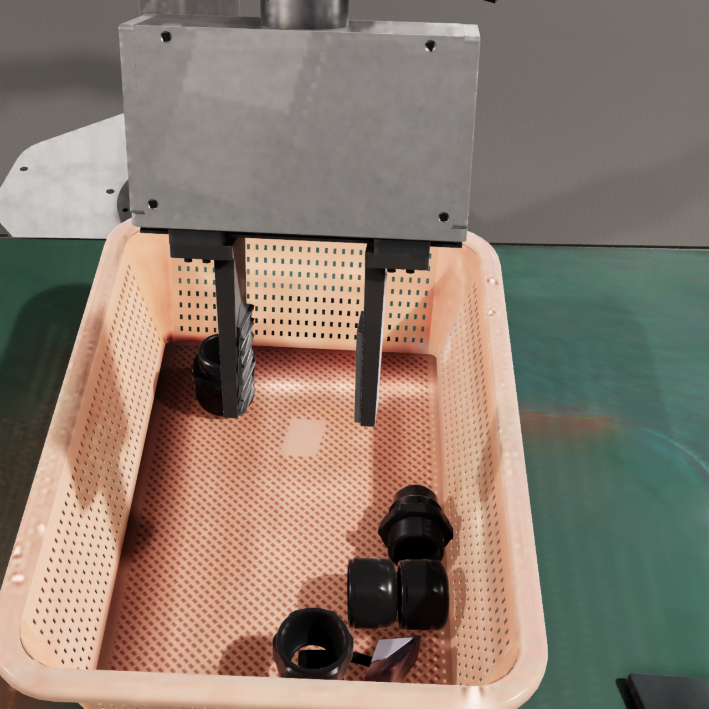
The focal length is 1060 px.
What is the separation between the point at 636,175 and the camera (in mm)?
2252

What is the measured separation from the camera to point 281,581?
24.24 inches

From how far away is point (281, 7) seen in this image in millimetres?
414

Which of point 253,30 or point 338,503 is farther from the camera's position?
point 338,503

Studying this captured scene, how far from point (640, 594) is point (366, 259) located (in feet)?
0.991

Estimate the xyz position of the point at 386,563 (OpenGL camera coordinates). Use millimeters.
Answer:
(18, -116, -584)

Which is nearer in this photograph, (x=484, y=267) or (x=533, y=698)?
(x=533, y=698)

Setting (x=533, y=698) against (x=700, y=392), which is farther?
(x=700, y=392)

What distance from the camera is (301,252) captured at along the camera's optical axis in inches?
28.25

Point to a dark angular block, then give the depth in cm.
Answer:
[394,657], 55.6 cm

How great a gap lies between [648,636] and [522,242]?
4.980 feet

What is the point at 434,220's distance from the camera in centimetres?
43.7

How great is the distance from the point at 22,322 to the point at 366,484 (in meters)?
0.286

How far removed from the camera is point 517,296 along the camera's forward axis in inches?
32.00

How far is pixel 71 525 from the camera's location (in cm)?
56.0

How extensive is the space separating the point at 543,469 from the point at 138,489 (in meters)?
0.260

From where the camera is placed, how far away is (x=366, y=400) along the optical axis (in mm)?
481

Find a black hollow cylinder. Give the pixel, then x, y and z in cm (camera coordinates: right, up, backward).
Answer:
(327, 630), at (-1.5, -14.7, -56.5)

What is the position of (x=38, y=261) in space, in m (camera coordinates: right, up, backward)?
(-0.243, 0.072, -0.814)
